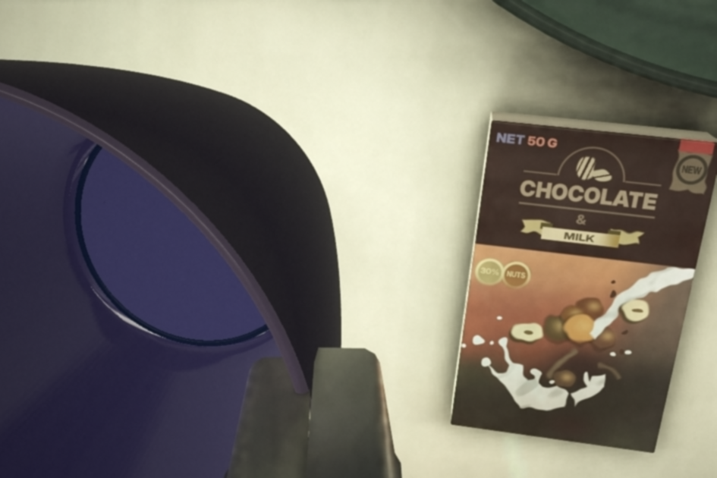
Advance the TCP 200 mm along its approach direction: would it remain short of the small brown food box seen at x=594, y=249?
no
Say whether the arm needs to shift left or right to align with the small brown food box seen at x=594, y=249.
right
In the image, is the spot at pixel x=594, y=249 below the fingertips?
no
